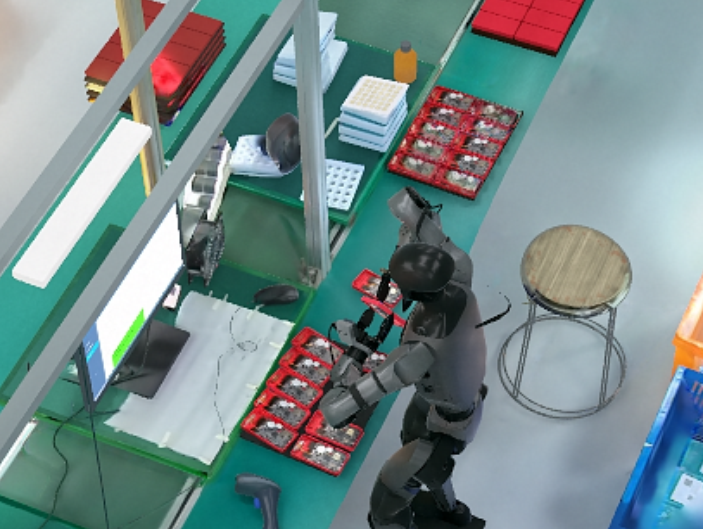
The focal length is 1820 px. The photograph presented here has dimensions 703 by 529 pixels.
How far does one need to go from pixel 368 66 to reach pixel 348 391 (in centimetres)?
130.5

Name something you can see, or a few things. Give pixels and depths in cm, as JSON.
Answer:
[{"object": "white sheet", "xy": [189, 381], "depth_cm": 436.3}]

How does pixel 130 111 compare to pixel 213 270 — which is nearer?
pixel 213 270

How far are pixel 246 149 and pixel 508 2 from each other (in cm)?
93.7

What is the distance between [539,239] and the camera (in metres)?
5.04

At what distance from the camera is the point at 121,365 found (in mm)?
4292

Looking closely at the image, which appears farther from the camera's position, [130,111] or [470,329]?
[130,111]

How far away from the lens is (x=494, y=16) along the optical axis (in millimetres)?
5173

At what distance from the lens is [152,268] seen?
4287 millimetres

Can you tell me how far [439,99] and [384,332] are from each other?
96.2 centimetres

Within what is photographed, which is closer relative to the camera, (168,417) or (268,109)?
(168,417)

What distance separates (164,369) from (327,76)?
41.38 inches

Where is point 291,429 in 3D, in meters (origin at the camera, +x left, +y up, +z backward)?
(0.142, -0.387, -4.281)

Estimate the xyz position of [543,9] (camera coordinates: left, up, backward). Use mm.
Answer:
(-546, 726, -5189)

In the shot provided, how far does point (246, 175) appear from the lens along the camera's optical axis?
15.751 feet

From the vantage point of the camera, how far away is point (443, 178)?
4786mm

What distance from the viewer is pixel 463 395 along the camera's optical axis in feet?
13.77

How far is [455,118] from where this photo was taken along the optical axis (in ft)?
16.16
